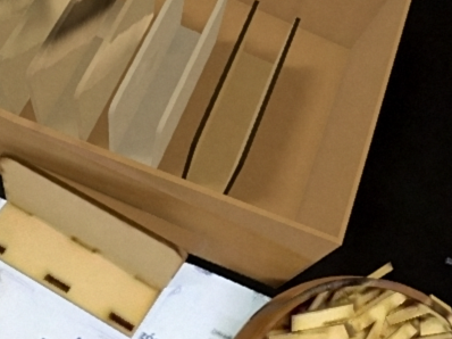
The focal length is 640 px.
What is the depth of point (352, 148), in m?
0.323
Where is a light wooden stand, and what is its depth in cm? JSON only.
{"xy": [105, 259], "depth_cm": 35.2}
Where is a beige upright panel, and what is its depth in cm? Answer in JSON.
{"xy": [67, 61], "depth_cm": 37.1}
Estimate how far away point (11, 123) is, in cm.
26.7
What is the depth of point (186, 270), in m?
0.363
